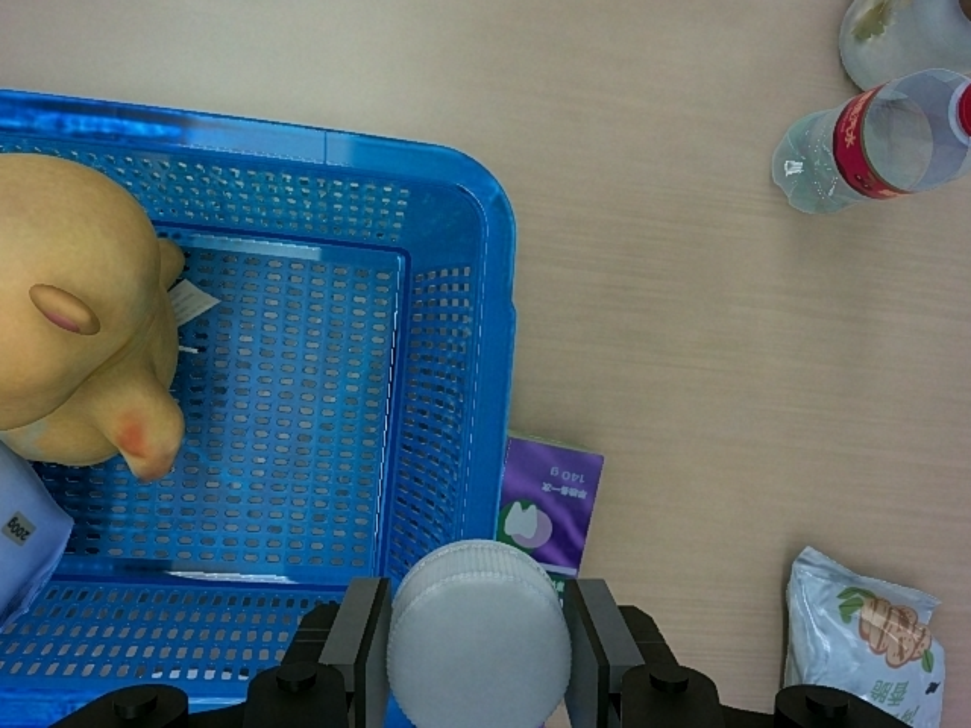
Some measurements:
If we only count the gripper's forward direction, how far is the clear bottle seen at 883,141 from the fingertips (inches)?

10.5 inches

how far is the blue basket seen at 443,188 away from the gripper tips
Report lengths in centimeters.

27.5 centimeters

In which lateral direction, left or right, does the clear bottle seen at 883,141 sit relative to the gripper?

right

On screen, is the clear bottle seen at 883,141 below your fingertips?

no

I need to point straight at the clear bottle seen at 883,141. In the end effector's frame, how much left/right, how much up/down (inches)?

7.8 inches to the right, 5.0 inches up

